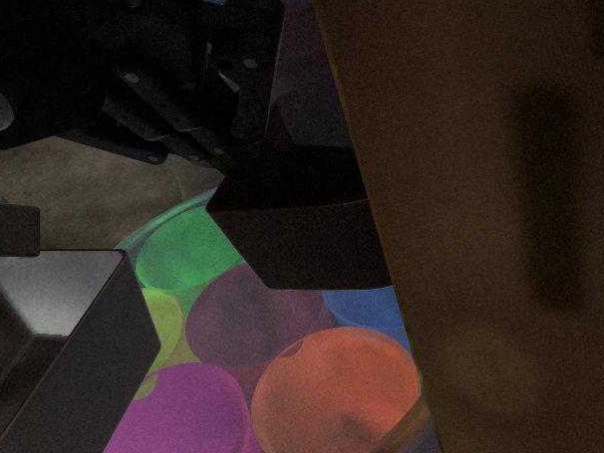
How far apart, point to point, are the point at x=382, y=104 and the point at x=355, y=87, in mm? 7
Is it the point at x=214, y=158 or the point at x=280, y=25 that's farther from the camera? point at x=214, y=158
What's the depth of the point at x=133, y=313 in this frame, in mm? 279
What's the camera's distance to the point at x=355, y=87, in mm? 148
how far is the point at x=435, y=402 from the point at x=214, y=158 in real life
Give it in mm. 143
